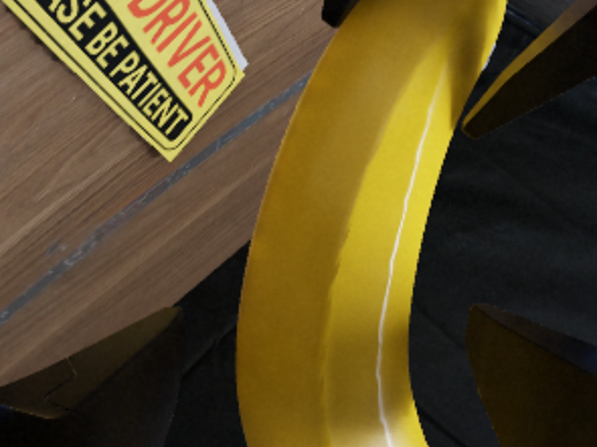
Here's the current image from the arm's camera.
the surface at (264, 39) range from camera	42.3 cm.
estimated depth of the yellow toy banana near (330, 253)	8.8 cm.
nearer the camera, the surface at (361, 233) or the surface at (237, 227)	The surface at (361, 233).
